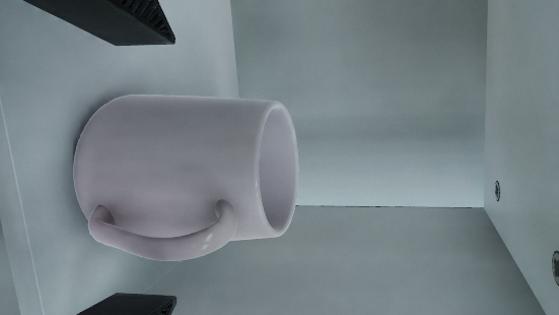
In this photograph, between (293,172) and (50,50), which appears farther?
(293,172)

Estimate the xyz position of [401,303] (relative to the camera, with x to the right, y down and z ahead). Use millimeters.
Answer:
(70, 82, 220)

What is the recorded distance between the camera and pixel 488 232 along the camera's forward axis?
301mm

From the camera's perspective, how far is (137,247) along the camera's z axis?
7.03 inches

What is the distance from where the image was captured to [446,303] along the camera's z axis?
8.45 inches

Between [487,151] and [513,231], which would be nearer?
[513,231]

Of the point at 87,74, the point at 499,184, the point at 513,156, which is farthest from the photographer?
the point at 499,184

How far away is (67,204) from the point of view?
0.691 ft

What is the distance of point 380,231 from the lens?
1.068 feet

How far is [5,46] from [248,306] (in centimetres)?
17.3

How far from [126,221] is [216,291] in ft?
0.271

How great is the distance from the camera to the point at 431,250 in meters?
0.281

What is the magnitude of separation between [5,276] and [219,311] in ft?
0.588

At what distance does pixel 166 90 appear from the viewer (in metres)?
0.291

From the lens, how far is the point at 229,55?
38.9 cm

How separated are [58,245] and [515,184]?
0.865 ft

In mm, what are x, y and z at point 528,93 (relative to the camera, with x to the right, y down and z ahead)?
(145, -37, 217)
